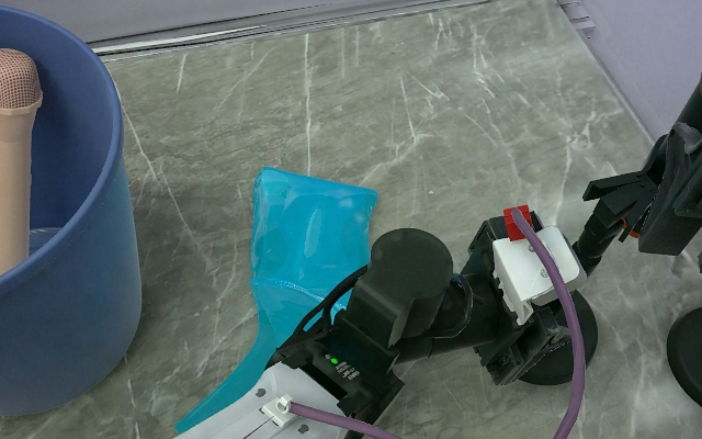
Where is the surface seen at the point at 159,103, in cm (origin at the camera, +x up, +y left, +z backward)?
(13.1, 21.6, -81.0)

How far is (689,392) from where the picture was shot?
0.654 metres

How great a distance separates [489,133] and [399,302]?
407 mm

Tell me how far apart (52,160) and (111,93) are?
196 millimetres

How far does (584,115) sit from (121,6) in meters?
0.553

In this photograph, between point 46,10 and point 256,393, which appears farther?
point 46,10

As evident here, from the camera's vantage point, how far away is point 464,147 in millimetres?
802

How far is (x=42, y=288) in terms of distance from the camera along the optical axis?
0.438m

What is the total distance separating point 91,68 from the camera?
504mm

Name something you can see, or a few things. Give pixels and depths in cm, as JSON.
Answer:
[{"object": "black stand", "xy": [587, 249], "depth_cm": 54.7}]

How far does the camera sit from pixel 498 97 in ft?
2.780

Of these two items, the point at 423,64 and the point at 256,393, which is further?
the point at 423,64

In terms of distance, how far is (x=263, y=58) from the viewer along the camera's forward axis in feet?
2.814

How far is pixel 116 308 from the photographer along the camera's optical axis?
1.834 feet

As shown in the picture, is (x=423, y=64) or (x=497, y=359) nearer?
(x=497, y=359)

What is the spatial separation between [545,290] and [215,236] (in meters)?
0.359

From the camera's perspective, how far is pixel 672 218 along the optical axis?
350mm

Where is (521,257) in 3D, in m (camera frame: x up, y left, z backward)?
(-0.026, -0.119, -0.498)
